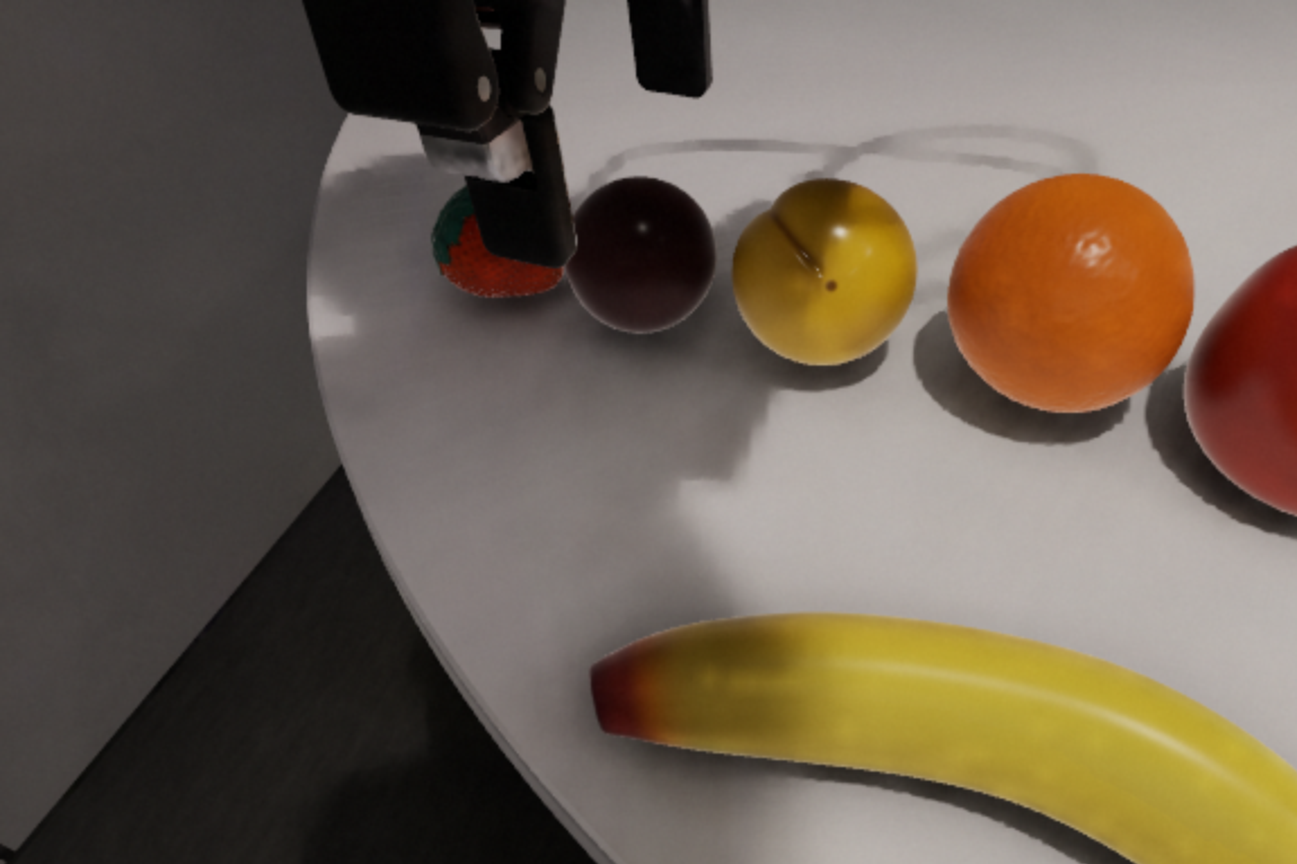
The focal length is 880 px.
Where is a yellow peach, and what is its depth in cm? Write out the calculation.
Position in the image: (792, 278)
Edge pixels: (755, 333), (897, 212)
Span in pixels = √((897 − 755)² + (333 − 212)²) = 187 px
Actual span ≈ 5.8 cm
Depth = focal length × actual span / span in pixels = 880 × 5.8 / 187 = 27.3 cm
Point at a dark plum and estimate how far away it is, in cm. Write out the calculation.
Position in the image: (637, 267)
Edge pixels: (628, 331), (656, 178)
Span in pixels = √((656 − 628)² + (331 − 178)²) = 156 px
Actual span ≈ 5.2 cm
Depth = focal length × actual span / span in pixels = 880 × 5.2 / 156 = 29.3 cm
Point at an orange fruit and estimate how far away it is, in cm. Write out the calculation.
Position in the image: (1119, 310)
Edge pixels: (1071, 174), (1071, 412)
Span in pixels = 412 − 174 = 238 px
Actual span ≈ 6.9 cm
Depth = focal length × actual span / span in pixels = 880 × 6.9 / 238 = 25.5 cm
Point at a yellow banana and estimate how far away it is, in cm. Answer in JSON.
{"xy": [1119, 736], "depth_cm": 17.6}
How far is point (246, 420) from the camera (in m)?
1.077
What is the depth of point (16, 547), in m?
0.838
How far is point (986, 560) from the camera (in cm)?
25.0
